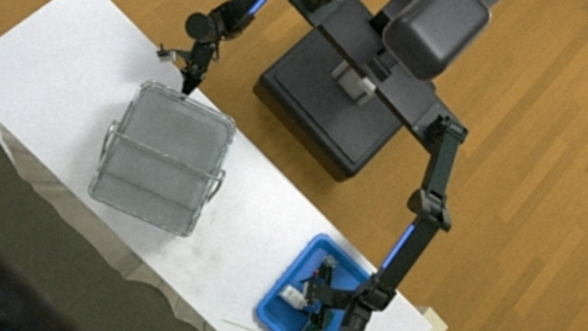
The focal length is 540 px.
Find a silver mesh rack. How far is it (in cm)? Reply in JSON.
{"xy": [146, 163], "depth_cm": 131.7}
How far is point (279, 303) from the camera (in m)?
1.503
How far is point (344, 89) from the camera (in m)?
2.125
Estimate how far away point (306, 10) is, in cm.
152.5
